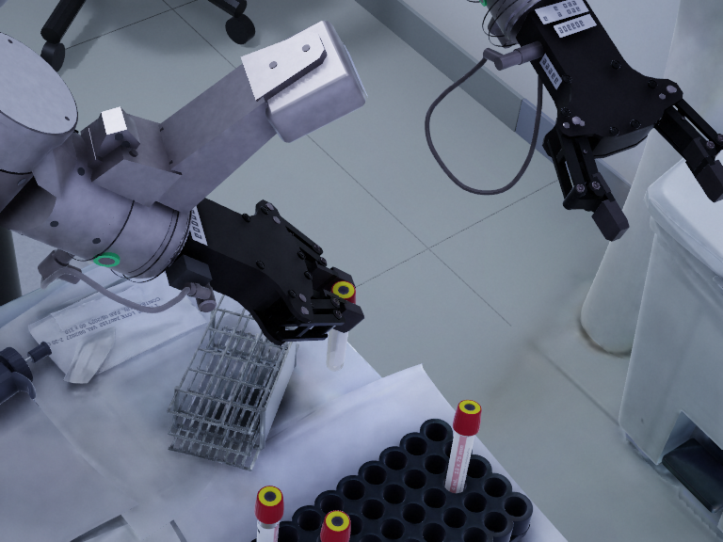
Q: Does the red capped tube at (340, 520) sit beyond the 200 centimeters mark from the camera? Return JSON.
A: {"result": false}
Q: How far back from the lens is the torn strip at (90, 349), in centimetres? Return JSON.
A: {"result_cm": 89.7}
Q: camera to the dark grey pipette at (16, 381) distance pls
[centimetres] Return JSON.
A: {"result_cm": 85.2}
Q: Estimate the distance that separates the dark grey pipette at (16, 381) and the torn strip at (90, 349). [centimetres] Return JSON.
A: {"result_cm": 6.2}
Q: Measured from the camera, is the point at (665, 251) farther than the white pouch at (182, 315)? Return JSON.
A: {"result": true}
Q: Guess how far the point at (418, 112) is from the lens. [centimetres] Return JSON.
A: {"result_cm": 232.5}
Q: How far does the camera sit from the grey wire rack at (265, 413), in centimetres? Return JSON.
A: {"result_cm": 83.3}
